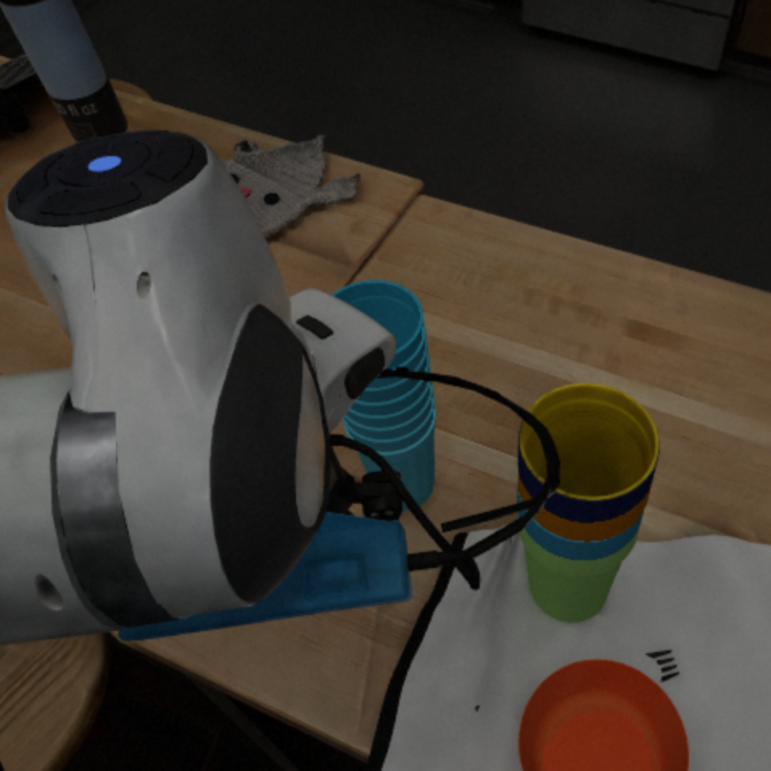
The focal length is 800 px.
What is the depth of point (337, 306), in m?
0.442
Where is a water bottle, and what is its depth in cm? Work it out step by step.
Location: (76, 98)
Edges: (40, 80), (96, 51)
Apparent span = √((96 - 40)² + (80 - 51)²) = 63 px
Actual span ≈ 6.9 cm
Distance = focal length × actual span / apparent span = 800 × 6.9 / 63 = 87.6 cm
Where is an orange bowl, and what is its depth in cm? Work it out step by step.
Location: (591, 770)
Edges: (518, 750), (688, 750)
Apparent span = 688 - 518 = 170 px
Actual span ≈ 12.0 cm
Distance = focal length × actual span / apparent span = 800 × 12.0 / 170 = 56.5 cm
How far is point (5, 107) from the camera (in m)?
1.053
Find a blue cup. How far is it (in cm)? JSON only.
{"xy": [588, 548], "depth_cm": 52.3}
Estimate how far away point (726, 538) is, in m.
0.694
